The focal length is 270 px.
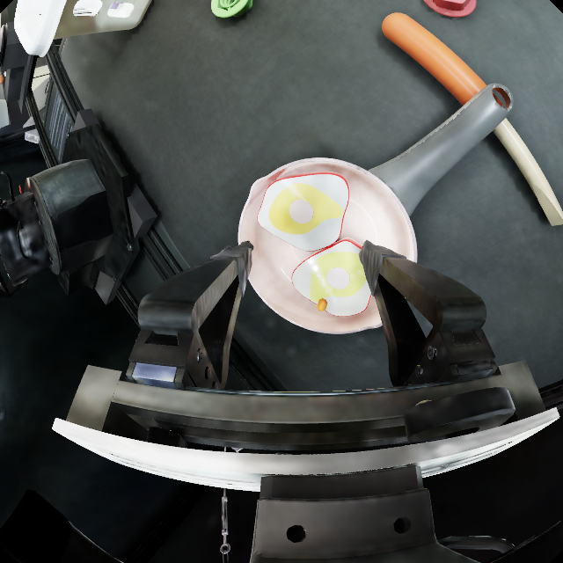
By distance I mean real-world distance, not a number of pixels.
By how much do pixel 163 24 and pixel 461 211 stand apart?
296mm

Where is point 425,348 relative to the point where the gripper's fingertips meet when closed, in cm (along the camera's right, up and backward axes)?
(3.6, -4.3, 6.5)

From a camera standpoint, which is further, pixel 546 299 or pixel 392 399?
pixel 546 299

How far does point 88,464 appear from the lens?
0.829 ft

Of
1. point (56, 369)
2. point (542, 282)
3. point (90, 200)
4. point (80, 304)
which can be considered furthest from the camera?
point (80, 304)

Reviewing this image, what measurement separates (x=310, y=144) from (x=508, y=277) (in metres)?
0.163

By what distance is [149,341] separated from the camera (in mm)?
76

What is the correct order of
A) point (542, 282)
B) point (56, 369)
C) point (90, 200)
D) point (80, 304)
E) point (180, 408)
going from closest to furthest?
point (180, 408), point (542, 282), point (90, 200), point (56, 369), point (80, 304)

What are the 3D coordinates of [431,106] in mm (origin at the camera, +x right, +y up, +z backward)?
(87, 101, -115)

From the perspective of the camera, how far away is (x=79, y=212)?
0.710ft

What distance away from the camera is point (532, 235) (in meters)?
0.116

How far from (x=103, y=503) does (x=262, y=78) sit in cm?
53.9

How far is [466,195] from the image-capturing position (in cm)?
13.0

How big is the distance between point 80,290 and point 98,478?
0.341 meters

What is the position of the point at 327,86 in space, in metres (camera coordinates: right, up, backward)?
(0.029, 0.123, -0.137)

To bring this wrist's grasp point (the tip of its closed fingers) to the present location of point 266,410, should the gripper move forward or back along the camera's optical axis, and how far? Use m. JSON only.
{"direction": "back", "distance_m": 0.086}

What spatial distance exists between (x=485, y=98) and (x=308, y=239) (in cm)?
13.5

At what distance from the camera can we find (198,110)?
7.28 inches

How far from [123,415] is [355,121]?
0.609ft

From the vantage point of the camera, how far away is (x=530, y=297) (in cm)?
13.2

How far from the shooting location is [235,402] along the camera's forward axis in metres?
0.063

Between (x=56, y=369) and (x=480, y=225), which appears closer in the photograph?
(x=480, y=225)

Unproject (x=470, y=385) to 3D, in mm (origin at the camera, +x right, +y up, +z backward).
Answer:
(56, -31, -61)

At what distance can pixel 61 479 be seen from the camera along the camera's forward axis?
8.25 inches

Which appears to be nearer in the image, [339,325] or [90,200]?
[339,325]

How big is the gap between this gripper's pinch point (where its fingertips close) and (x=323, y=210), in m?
0.028

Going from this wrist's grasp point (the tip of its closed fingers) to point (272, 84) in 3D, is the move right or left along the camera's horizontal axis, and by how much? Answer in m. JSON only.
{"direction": "left", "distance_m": 0.021}
